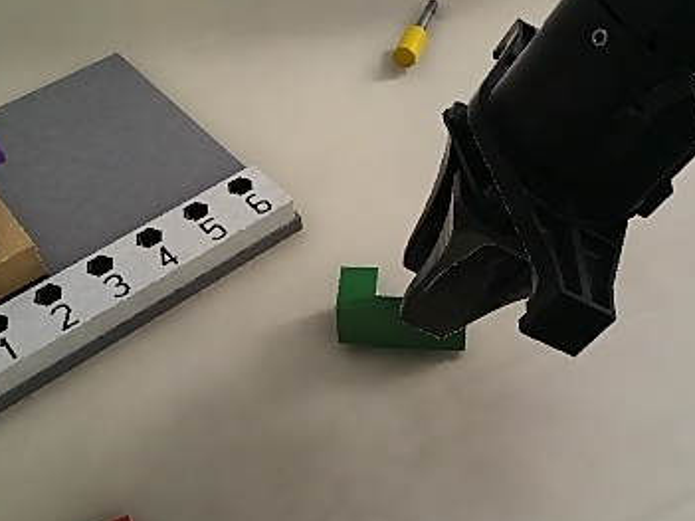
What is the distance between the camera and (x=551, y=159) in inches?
11.20

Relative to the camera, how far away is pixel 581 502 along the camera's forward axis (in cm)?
34.3

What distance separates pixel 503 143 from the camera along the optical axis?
0.289m

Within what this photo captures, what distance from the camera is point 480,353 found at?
39.0 cm

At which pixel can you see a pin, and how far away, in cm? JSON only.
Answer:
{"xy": [418, 38], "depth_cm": 52.5}

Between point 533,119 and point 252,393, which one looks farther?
point 252,393

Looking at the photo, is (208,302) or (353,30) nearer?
(208,302)

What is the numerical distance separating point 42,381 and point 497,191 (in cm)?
21.7

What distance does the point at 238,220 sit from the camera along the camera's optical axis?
0.418 meters

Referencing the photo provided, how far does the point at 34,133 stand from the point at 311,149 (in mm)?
156

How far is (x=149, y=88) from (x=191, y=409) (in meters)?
0.217

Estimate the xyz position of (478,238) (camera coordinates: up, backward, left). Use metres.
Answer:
(0.007, -0.297, -0.044)

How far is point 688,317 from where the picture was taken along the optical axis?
0.397m

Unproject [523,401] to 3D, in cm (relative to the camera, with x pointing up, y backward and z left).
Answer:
(-5.8, -37.4, -7.3)

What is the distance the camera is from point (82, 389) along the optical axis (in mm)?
388

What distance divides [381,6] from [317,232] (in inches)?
8.04

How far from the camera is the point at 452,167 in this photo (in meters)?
0.338

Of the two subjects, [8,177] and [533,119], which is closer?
[533,119]
